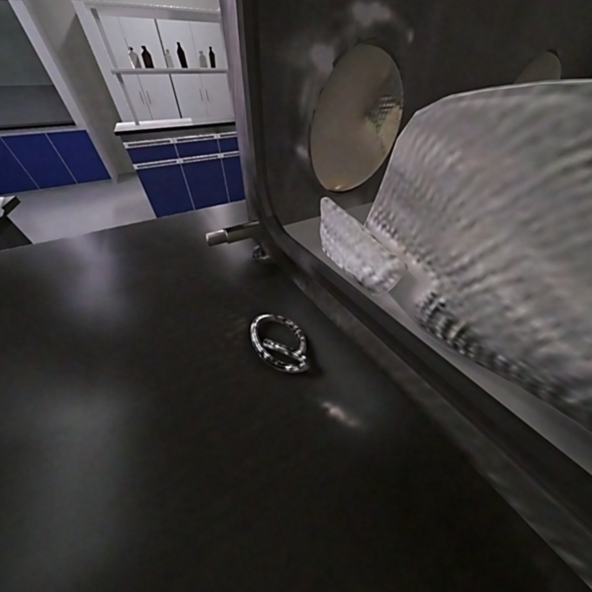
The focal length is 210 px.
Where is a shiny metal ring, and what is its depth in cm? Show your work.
Position in the image: (274, 346)
Edge pixels: (255, 348), (305, 338)
Span in pixels = sqrt((305 - 255)^2 + (348 - 338)^2) = 51 px
Actual span: about 4.2 cm
Distance = focal length * actual span / span in pixels = 210 * 4.2 / 51 = 17.3 cm
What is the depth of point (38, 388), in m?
0.16
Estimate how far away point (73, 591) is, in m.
0.09
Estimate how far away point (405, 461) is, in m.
0.12
